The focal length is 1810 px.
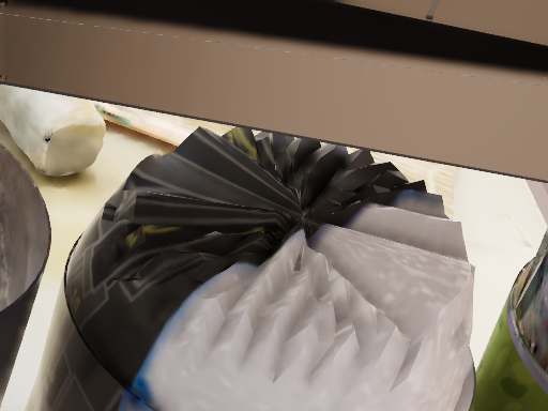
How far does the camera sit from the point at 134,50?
1.481 ft

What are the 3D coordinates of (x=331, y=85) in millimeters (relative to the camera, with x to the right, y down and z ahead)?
(15, -31, 467)

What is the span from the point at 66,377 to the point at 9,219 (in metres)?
0.071

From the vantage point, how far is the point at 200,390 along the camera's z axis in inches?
24.23

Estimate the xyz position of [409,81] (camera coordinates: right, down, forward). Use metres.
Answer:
(0.035, -0.032, 0.471)

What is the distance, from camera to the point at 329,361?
61.2 centimetres

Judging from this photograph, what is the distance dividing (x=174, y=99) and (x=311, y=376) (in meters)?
0.180

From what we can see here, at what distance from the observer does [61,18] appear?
0.444 m

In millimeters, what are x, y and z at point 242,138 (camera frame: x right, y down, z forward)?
(-12, -26, 701)

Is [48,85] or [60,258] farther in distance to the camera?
[60,258]

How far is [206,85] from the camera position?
46.0 cm

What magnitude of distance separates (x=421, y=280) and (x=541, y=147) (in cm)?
16.1

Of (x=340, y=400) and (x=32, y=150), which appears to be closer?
(x=340, y=400)

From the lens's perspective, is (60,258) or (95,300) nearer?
(95,300)

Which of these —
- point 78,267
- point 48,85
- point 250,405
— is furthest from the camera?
point 78,267

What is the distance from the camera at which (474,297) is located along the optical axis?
1.011 meters

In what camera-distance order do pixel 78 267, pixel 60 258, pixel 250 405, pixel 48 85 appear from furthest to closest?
pixel 60 258 > pixel 78 267 > pixel 250 405 > pixel 48 85

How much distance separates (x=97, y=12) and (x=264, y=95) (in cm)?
4.9

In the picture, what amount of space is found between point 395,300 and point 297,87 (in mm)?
188

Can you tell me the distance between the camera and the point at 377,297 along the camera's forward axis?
2.102 ft

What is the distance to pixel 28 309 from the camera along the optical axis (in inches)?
24.78

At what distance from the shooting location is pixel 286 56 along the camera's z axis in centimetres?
46.0

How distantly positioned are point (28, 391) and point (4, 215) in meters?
0.159
